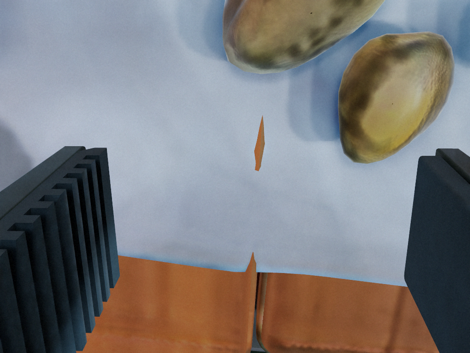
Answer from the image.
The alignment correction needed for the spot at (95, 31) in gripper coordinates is 6 cm left and 2 cm up.
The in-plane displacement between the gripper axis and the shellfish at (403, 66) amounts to 5 cm right and 1 cm up.
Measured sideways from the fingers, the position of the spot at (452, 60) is 6 cm right.
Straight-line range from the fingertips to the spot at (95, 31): 13 cm.
